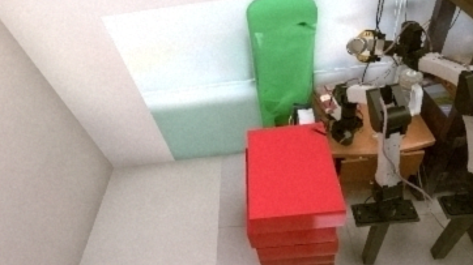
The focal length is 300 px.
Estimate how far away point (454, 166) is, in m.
1.336
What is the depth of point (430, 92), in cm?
127.8
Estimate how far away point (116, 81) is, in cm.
147.3
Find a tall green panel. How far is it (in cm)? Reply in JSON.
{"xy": [295, 18], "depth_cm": 122.0}
